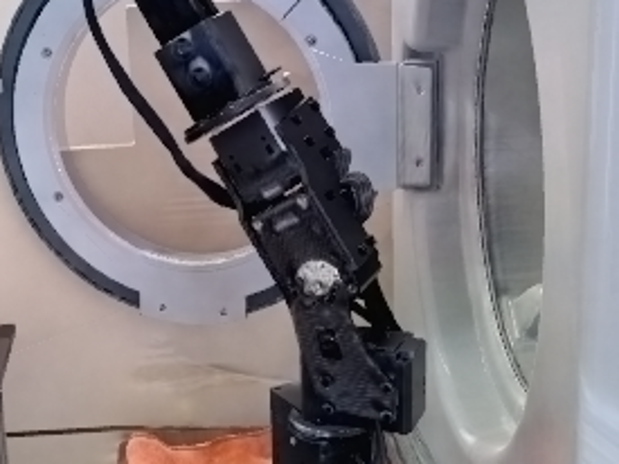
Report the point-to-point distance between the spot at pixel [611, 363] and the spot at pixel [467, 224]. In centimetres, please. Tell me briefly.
29.6 centimetres
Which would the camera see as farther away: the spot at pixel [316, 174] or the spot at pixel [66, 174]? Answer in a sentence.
The spot at pixel [66, 174] is further away.
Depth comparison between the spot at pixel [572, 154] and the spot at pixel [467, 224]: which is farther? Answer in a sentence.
The spot at pixel [467, 224] is further away.
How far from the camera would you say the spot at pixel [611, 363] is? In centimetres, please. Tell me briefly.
Estimated at 49.7 centimetres.
